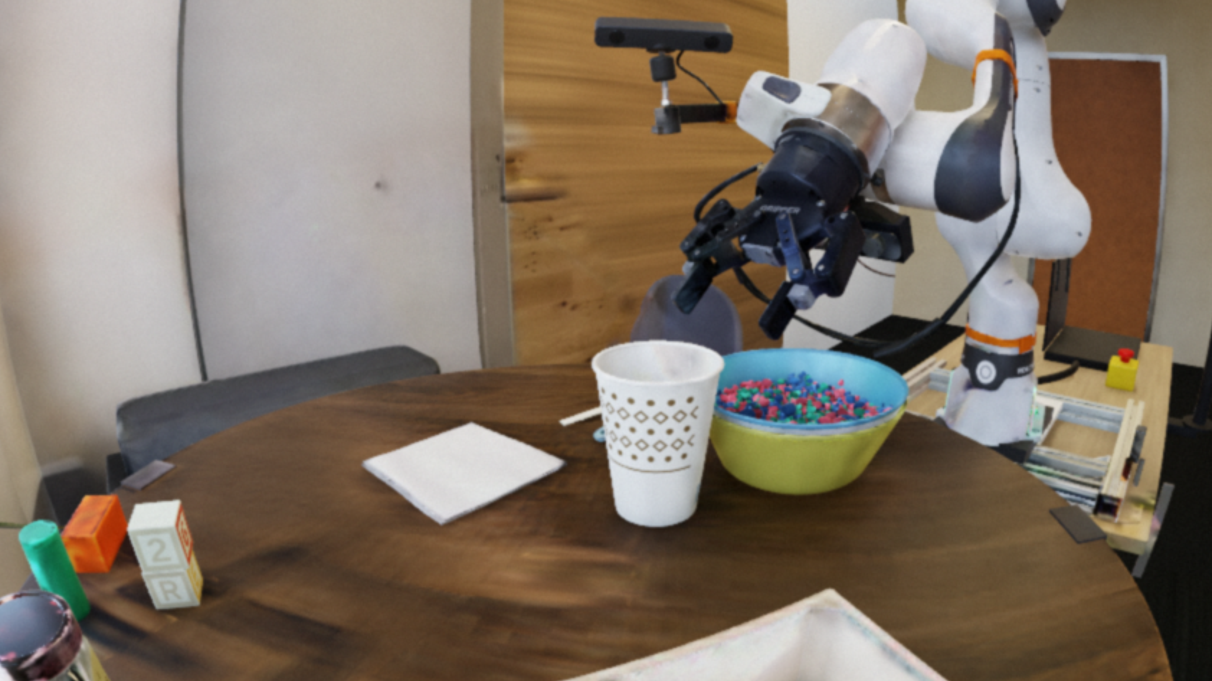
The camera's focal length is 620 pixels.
- depth to the green cylinder block located at <52, 555>: 0.23 m
- farther object (the white napkin | the orange block located at <85, 540>): The white napkin
- distance between the orange block located at <85, 540> and the green cylinder block located at <52, 555>: 0.06 m
- breadth of the white cup: 0.07 m
- less depth (the white toy blocks located at <156, 543> vs the yellow green bowl located at <776, 467>): The white toy blocks
